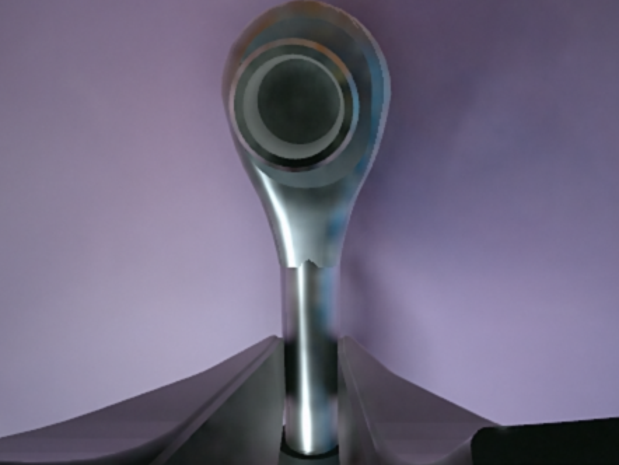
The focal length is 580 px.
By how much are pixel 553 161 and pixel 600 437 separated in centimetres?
12.2

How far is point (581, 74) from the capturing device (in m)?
0.123

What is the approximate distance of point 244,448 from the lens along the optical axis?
0.072 meters

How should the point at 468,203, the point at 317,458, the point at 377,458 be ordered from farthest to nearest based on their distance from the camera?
1. the point at 468,203
2. the point at 317,458
3. the point at 377,458

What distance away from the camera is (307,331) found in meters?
0.107

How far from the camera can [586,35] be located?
121 mm

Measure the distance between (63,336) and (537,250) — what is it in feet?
0.391

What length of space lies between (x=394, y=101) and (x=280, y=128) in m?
0.055

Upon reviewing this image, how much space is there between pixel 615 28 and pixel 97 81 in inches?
4.41

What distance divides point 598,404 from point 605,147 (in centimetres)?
6.6

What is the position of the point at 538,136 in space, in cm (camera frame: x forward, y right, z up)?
(12.7, 5.1, 2.1)

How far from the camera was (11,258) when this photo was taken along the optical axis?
0.144 m

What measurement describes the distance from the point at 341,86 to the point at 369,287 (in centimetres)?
7.7

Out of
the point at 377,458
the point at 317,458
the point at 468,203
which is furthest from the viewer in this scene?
the point at 468,203

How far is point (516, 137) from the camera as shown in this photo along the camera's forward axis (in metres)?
0.128

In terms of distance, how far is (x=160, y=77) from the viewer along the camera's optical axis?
5.10 inches

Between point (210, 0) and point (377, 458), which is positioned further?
point (210, 0)

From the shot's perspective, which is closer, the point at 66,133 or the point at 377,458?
the point at 377,458

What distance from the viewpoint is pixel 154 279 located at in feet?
0.467

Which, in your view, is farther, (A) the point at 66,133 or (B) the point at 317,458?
(A) the point at 66,133

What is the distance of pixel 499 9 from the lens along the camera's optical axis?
121 millimetres

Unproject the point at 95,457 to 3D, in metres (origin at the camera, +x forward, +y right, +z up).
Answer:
(0.035, -0.013, -0.014)

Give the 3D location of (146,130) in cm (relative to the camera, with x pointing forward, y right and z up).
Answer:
(13.3, -3.7, 2.3)
